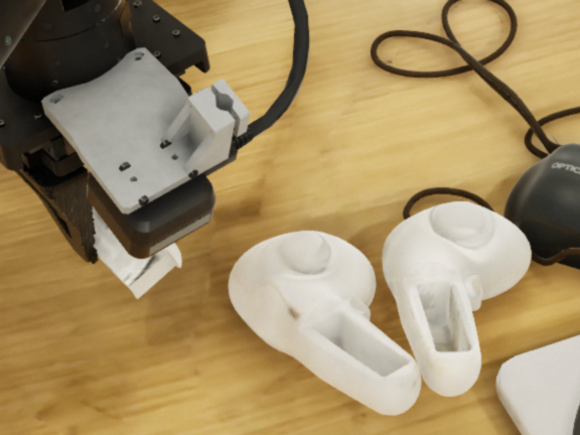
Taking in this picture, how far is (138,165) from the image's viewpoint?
854 mm

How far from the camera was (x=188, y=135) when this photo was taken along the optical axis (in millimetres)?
863

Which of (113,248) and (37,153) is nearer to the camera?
(37,153)

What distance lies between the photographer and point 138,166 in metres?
0.854

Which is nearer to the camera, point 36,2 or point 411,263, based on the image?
point 36,2

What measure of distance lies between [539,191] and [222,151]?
21.5 cm

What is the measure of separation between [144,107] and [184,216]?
0.160ft

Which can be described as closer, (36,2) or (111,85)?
(36,2)

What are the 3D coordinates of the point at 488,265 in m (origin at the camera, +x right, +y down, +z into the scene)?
(0.092, 0.022, 0.975)

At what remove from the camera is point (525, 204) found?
101.7 centimetres

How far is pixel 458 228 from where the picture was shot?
3.190 ft

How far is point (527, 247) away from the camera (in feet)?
3.273

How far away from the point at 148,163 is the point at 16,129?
0.210 feet

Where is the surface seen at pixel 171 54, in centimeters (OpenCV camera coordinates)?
(-5.1, -7.0, 90.7)

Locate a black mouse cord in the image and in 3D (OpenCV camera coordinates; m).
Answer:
(452, 43), at (0.085, -0.091, 1.109)

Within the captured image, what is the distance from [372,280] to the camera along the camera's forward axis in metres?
0.978

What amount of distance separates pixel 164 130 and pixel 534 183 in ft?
0.759

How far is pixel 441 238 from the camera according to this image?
0.968 m
